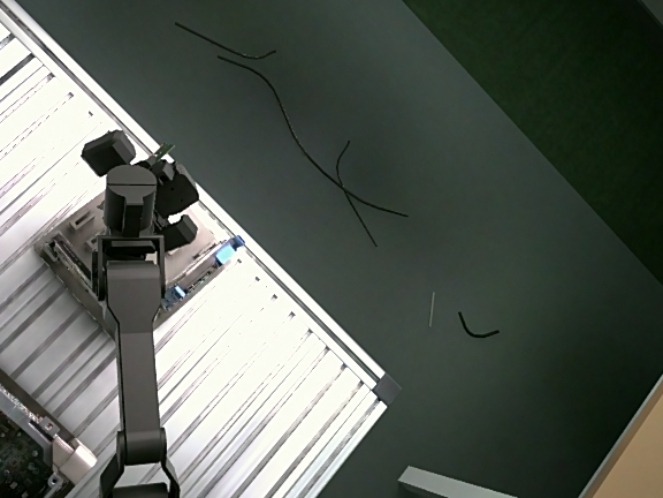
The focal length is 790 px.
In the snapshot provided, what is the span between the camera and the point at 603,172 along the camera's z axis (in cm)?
257.6

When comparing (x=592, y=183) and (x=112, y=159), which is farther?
(x=592, y=183)

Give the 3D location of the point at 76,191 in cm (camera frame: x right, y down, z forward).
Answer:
(-38.0, -8.5, 116.0)

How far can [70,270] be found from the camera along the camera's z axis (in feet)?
3.630

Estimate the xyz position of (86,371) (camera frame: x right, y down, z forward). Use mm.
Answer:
(-355, 178, 1129)

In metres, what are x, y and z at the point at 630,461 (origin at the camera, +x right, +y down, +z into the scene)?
(0.570, 0.406, 1.535)

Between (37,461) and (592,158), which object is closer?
(37,461)

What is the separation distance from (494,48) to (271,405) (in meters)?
1.654

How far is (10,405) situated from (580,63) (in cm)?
220.7

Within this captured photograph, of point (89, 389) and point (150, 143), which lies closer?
point (89, 389)

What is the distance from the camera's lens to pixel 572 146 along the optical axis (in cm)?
254.7

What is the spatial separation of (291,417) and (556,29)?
1.853m

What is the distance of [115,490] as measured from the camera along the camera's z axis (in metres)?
0.850

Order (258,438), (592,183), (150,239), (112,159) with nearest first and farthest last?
(150,239)
(112,159)
(258,438)
(592,183)

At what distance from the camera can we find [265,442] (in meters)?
1.209

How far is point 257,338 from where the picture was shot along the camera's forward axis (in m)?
1.228

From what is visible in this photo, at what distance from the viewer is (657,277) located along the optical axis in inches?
102.08

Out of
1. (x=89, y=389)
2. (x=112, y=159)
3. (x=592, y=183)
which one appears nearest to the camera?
(x=112, y=159)

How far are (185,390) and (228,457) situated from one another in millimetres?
120

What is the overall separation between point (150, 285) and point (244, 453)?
0.416 metres

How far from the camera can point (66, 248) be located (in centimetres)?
106.1

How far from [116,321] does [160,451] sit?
15.1 centimetres

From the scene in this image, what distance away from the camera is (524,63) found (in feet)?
8.289
